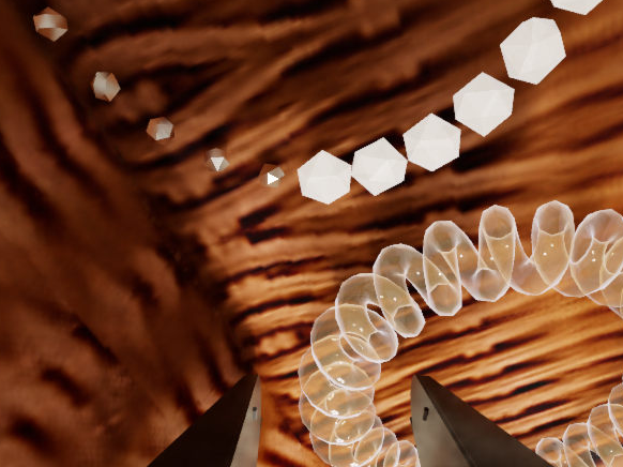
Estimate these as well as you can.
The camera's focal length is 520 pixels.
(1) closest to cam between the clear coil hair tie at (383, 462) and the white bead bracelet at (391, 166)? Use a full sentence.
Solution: Measured from the camera, the closer of the clear coil hair tie at (383, 462) and the white bead bracelet at (391, 166) is the white bead bracelet.
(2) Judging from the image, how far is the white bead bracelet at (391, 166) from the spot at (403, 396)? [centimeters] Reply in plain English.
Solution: Straight-line distance, the white bead bracelet at (391, 166) to the spot at (403, 396): 4.2 cm.
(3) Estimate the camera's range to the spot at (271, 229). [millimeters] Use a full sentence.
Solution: Relative to the camera, the spot at (271, 229) sits at a depth of 61 mm.
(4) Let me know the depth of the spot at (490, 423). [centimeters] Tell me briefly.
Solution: The spot at (490, 423) is at a depth of 4.9 cm.
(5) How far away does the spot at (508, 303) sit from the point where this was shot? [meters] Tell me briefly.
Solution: The spot at (508, 303) sits 0.068 m from the camera.
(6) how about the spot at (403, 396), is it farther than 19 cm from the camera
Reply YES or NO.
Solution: NO
